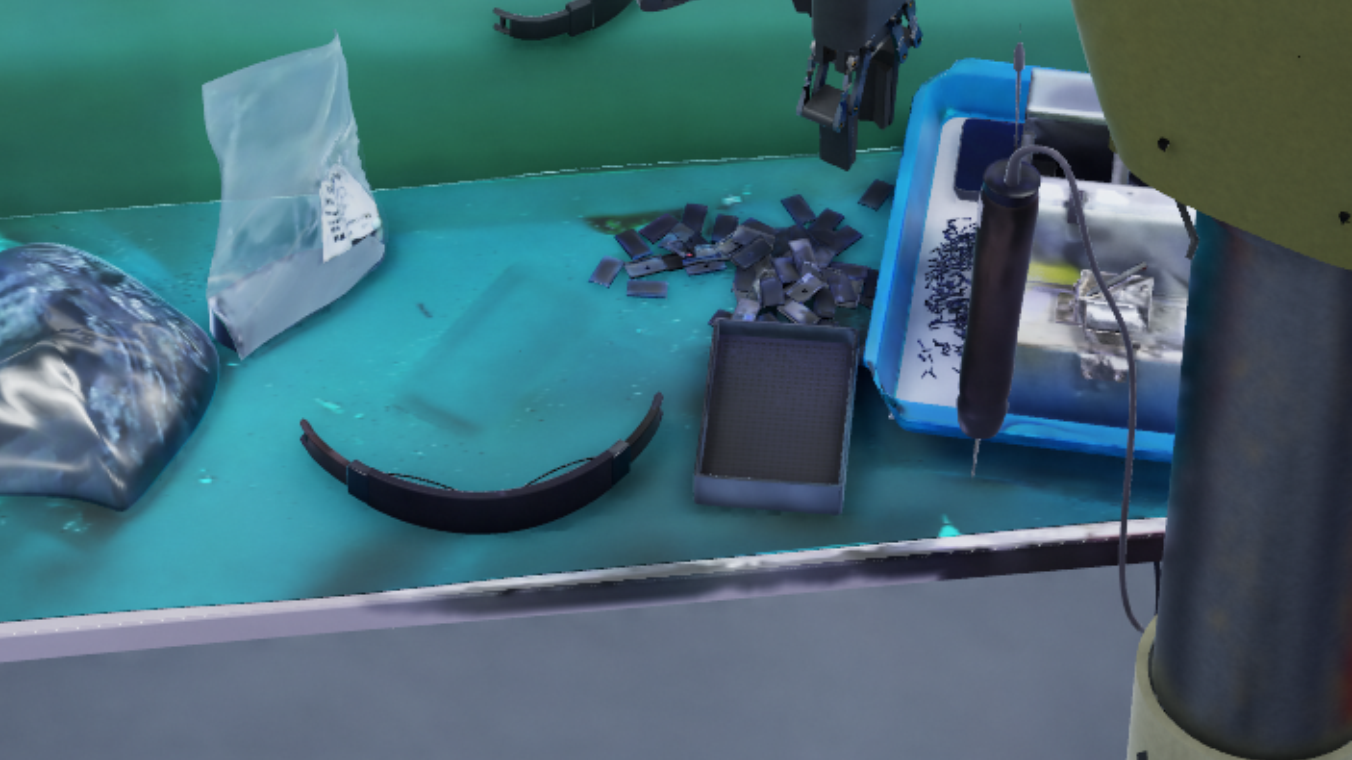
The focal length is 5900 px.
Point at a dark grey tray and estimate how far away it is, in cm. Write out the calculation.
Location: (758, 401)
Edges: (702, 408), (851, 424)
Apparent span = sqrt((851 - 702)**2 + (424 - 408)**2) = 150 px
True span ~ 10.0 cm
Depth = focal length * true span / apparent span = 5900 * 10.0 / 150 = 393.3 cm
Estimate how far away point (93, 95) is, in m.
4.20
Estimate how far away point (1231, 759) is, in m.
3.50
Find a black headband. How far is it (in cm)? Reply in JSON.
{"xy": [558, 505], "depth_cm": 386.7}
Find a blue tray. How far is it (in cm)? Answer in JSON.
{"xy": [935, 120], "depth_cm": 414.7}
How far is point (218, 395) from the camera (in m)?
3.97
